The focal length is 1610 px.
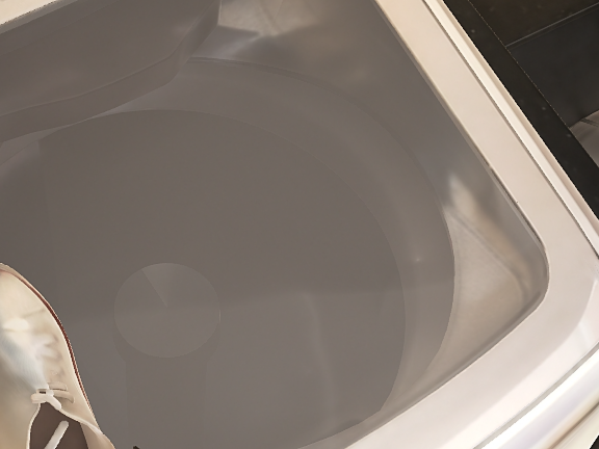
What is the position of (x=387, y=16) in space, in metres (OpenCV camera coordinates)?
(0.068, -0.160, 1.235)

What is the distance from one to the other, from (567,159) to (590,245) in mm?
191

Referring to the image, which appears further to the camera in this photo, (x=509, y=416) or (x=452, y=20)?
(x=452, y=20)

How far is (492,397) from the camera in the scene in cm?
112.6

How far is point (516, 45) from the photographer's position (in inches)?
57.35

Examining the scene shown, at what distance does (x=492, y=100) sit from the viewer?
1221 mm

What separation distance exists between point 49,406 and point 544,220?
38.5cm

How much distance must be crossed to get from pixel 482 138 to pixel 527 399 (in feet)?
0.66

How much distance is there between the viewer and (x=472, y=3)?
4.816ft

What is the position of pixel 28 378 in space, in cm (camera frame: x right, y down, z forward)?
(-17.0, 9.7, 101.2)

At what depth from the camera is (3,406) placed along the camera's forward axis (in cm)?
101.3

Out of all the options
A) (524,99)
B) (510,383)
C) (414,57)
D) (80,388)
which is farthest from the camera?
(524,99)

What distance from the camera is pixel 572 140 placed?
1368 mm

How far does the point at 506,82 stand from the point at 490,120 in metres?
0.19

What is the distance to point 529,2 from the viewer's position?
1.48 m

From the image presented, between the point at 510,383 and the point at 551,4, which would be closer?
the point at 510,383

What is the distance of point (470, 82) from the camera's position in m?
1.22
